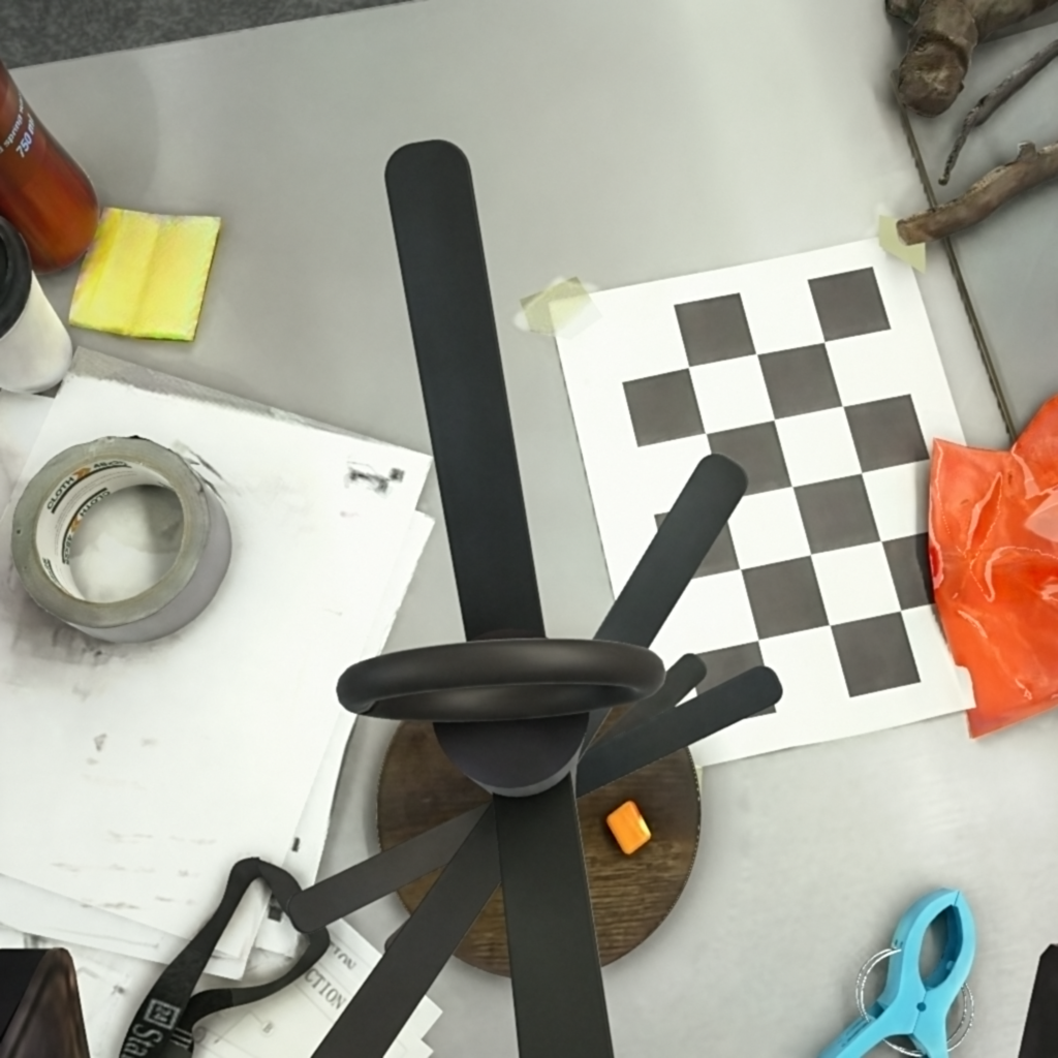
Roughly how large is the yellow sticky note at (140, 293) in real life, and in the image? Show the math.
Real span ≈ 7.7 cm
Edge pixels: (131, 337), (157, 213)
Span in pixels = √((157 - 131)² + (337 - 213)²) = 127 px
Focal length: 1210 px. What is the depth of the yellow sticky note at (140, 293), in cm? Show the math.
Distance from the camera = focal length × real span / span in pixels = 1210 × 7.7 / 127 = 73.4 cm
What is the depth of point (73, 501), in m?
0.653
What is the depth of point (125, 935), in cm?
62.1
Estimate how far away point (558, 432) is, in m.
0.692
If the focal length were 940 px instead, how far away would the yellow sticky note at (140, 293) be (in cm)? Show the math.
Distance from the camera = focal length × real span / span in pixels = 940 × 7.7 / 127 = 57.0 cm
